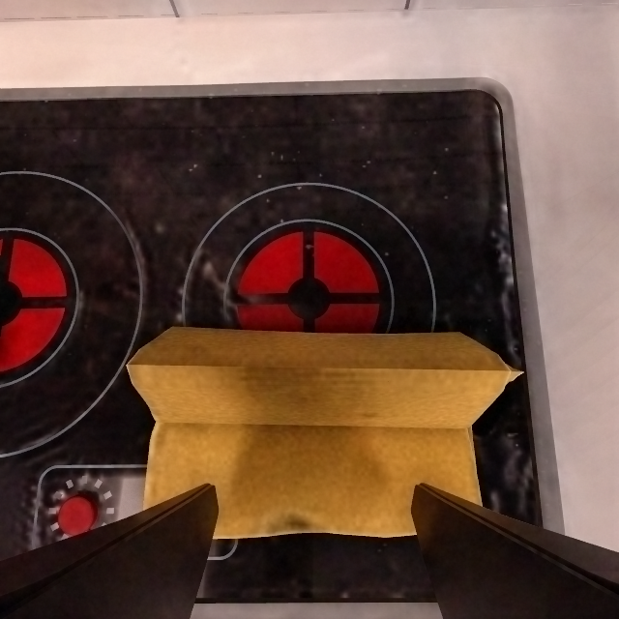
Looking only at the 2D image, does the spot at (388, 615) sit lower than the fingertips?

yes

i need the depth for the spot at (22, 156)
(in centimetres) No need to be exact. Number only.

14

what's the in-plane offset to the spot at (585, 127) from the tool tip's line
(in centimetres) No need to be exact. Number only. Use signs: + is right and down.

[11, -10]

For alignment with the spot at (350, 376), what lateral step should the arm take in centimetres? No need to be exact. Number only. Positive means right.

1

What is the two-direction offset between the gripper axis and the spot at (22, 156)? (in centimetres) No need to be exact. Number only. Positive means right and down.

[-12, -9]

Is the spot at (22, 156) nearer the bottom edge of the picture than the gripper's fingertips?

no

